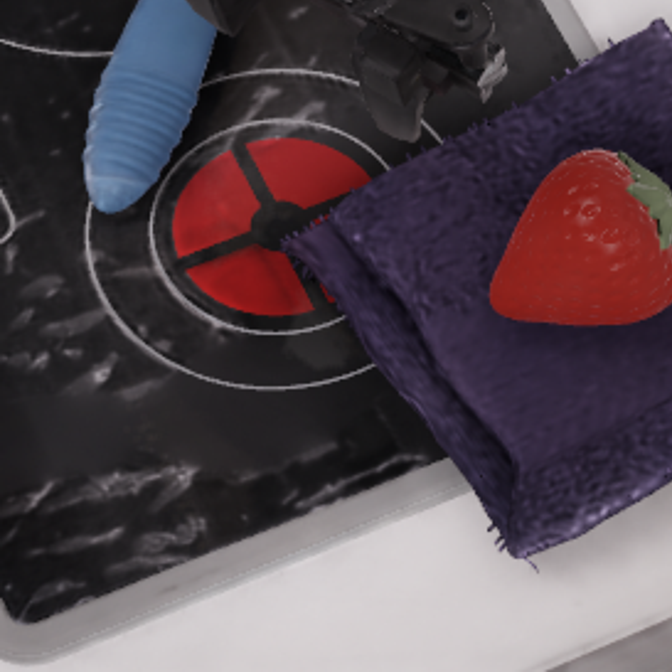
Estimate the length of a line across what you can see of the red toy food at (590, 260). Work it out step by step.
Real size ≈ 4.0 cm
Endpoints: (590, 150), (590, 324)
Size in the image = 324 - 150 = 174 px
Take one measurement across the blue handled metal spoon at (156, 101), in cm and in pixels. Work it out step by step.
Real size ≈ 2.4 cm
Endpoints: (101, 74), (189, 118)
Size in the image = sqrt((189 - 101)^2 + (118 - 74)^2) = 98 px
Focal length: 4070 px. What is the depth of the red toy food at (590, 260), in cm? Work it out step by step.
Distance from the camera = focal length * real size / size in the image = 4070 * 4.0 / 174 = 93.6 cm
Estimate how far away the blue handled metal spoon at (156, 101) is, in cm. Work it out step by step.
Distance from the camera = focal length * real size / size in the image = 4070 * 2.4 / 98 = 99.7 cm
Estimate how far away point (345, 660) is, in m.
0.912
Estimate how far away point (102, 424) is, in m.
0.937
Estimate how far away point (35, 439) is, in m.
0.934
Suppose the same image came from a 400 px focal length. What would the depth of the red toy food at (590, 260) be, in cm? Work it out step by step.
Distance from the camera = focal length * real size / size in the image = 400 * 4.0 / 174 = 9.2 cm
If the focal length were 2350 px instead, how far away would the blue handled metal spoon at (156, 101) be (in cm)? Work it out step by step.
Distance from the camera = focal length * real size / size in the image = 2350 * 2.4 / 98 = 57.6 cm
